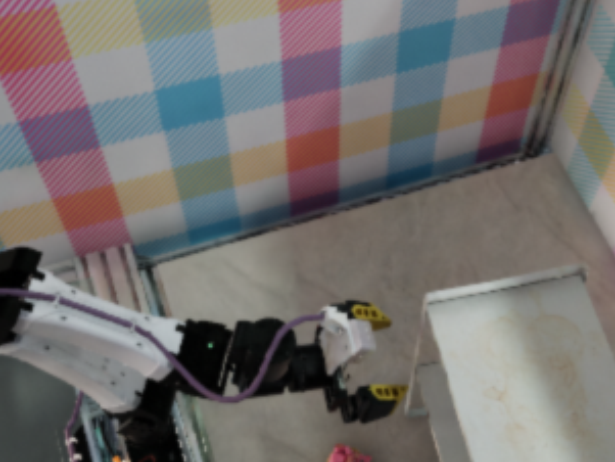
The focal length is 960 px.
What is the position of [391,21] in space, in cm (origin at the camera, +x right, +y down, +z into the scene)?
(11.8, -29.2, 133.5)

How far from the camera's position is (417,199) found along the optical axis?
1607 millimetres

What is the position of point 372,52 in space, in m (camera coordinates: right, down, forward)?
(0.095, -0.257, 1.376)

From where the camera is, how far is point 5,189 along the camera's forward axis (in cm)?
137.6

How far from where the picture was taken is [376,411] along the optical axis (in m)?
1.161

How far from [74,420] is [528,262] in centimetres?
73.3

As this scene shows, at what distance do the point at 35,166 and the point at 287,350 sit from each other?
0.494m

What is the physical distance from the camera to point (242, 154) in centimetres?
147.4

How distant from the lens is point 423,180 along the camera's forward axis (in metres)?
1.686

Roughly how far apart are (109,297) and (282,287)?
267mm

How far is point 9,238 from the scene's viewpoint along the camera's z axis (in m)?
1.469

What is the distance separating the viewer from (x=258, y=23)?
126.0 cm

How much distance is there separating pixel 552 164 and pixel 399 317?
409 millimetres

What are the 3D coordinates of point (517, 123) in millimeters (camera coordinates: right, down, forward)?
(369, -188, 1652)

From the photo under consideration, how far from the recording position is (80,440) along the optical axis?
4.734ft

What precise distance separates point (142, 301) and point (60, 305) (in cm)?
43.2

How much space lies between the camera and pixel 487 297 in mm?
1127
